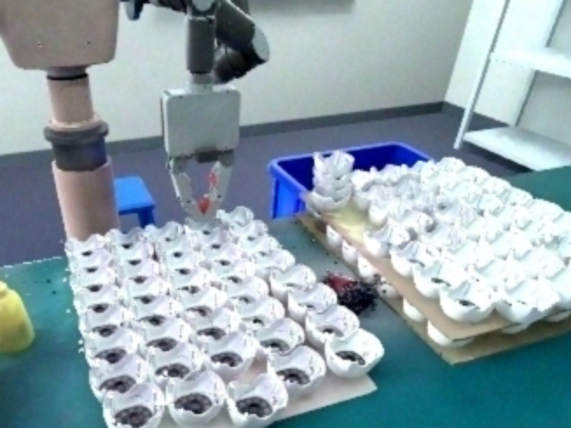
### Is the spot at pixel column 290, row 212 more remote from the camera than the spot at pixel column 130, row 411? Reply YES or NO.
YES

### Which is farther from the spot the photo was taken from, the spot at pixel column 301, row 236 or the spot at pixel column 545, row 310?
spot at pixel column 301, row 236

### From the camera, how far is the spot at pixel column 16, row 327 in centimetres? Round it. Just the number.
64

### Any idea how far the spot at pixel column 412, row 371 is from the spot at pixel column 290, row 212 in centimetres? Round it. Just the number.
94

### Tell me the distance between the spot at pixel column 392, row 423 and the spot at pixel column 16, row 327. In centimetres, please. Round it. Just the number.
57

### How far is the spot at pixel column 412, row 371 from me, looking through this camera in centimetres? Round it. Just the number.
73

